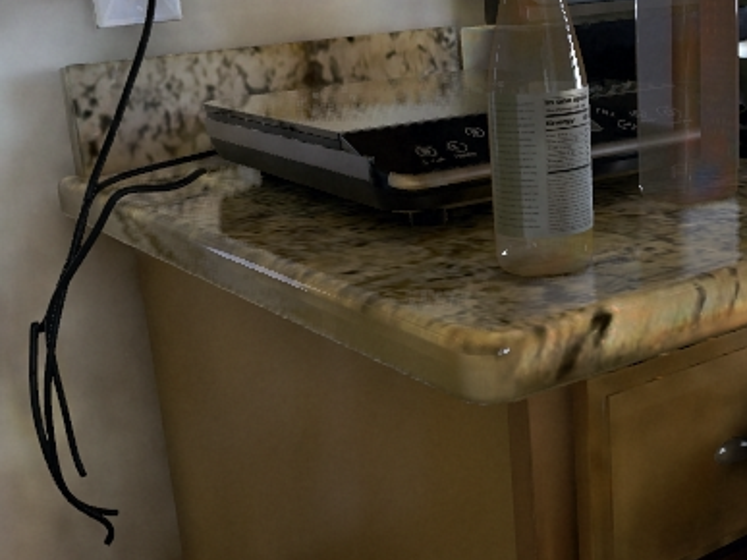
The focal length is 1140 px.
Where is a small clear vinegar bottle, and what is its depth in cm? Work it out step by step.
Location: (547, 120)
Endpoints: (488, 131), (590, 127)
Apparent span = sqrt((590 - 488)^2 + (131 - 127)^2) = 102 px
Actual span ≈ 5.4 cm
Distance = focal length * actual span / apparent span = 1140 * 5.4 / 102 = 60.4 cm
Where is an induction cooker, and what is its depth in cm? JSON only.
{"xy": [442, 138], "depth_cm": 76.0}
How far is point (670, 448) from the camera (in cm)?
63.6
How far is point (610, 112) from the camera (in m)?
0.830
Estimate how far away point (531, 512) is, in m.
0.612
